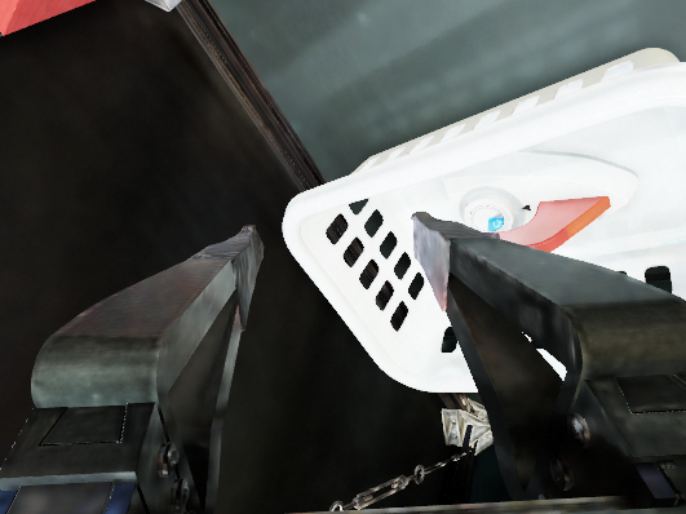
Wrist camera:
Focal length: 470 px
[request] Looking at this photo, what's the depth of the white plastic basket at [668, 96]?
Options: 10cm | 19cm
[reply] 19cm
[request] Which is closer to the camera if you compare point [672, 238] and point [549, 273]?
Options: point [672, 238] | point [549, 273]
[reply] point [549, 273]
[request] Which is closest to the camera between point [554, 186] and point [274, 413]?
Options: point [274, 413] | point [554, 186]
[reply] point [554, 186]
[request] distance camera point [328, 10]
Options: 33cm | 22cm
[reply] 33cm
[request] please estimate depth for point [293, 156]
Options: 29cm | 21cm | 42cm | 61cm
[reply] 42cm
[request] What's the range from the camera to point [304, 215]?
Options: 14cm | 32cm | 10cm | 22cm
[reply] 32cm
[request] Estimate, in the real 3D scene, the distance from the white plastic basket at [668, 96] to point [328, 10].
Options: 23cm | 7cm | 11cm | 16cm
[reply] 23cm
